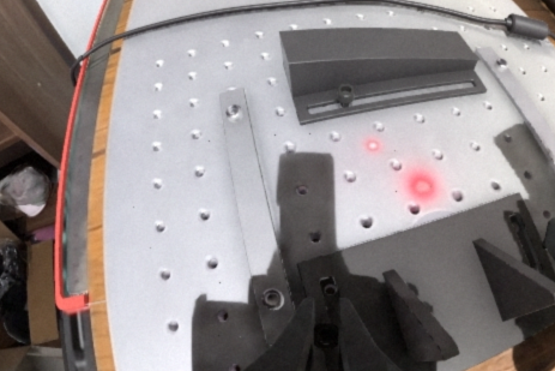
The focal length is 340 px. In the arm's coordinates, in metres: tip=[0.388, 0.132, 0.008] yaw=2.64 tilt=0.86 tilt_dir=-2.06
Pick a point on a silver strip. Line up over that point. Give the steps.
Silver strip: at (259, 226)
Where the gripper would land: (328, 316)
Gap right in the picture ≈ -0.032 m
Gap up in the picture ≈ 0.040 m
Picture right, in the arm's axes = (cos(yaw), sin(yaw)) = (cos(2.64), sin(2.64)) = (-0.877, 0.481)
Picture up, in the arm's axes = (-sin(yaw), cos(yaw)) = (-0.481, -0.877)
Move = gap right × picture right + gap up × picture up = -0.032 × (-0.877, 0.481) + 0.040 × (-0.481, -0.877) = (0.009, -0.050) m
Target = tip + move = (0.388, 0.132) + (0.009, -0.050) = (0.397, 0.082) m
Length of the move = √(0.009² + (-0.050)²) = 0.051 m
Already lined up (within 0.02 m)? 0.051 ≥ 0.02, so no
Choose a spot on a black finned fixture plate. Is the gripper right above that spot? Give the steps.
Black finned fixture plate: at (474, 291)
Where the gripper would land: (328, 316)
Gap right in the picture ≈ 0.066 m
Gap up in the picture ≈ 0.009 m
Picture right, in the arm's axes = (cos(yaw), sin(yaw)) = (cos(2.64), sin(2.64)) = (-0.877, 0.481)
Picture up, in the arm's axes = (-sin(yaw), cos(yaw)) = (-0.481, -0.877)
Move = gap right × picture right + gap up × picture up = 0.066 × (-0.877, 0.481) + 0.009 × (-0.481, -0.877) = (-0.062, 0.024) m
Target = tip + move = (0.388, 0.132) + (-0.062, 0.024) = (0.326, 0.156) m
Length of the move = √((-0.062)² + 0.024²) = 0.066 m
Lined up (within 0.02 m)? 0.066 ≥ 0.02, so no
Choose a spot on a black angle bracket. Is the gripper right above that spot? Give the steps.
Black angle bracket: at (307, 75)
Where the gripper would land: (328, 316)
Gap right in the picture ≈ -0.012 m
Gap up in the picture ≈ 0.119 m
Picture right, in the arm's axes = (cos(yaw), sin(yaw)) = (cos(2.64), sin(2.64)) = (-0.877, 0.481)
Picture up, in the arm's axes = (-sin(yaw), cos(yaw)) = (-0.481, -0.877)
Move = gap right × picture right + gap up × picture up = -0.012 × (-0.877, 0.481) + 0.119 × (-0.481, -0.877) = (-0.047, -0.110) m
Target = tip + move = (0.388, 0.132) + (-0.047, -0.110) = (0.341, 0.022) m
Length of the move = √((-0.047)² + (-0.110)²) = 0.120 m
Lined up (within 0.02 m)? 0.120 ≥ 0.02, so no
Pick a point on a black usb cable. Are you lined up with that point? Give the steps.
Black usb cable: at (536, 25)
Where the gripper would land: (328, 316)
Gap right in the picture ≈ 0.163 m
Gap up in the picture ≈ 0.200 m
Picture right, in the arm's axes = (cos(yaw), sin(yaw)) = (cos(2.64), sin(2.64)) = (-0.877, 0.481)
Picture up, in the arm's axes = (-sin(yaw), cos(yaw)) = (-0.481, -0.877)
Move = gap right × picture right + gap up × picture up = 0.163 × (-0.877, 0.481) + 0.200 × (-0.481, -0.877) = (-0.239, -0.097) m
Target = tip + move = (0.388, 0.132) + (-0.239, -0.097) = (0.149, 0.035) m
Length of the move = √((-0.239)² + (-0.097)²) = 0.258 m
Lined up (within 0.02 m)? 0.258 ≥ 0.02, so no
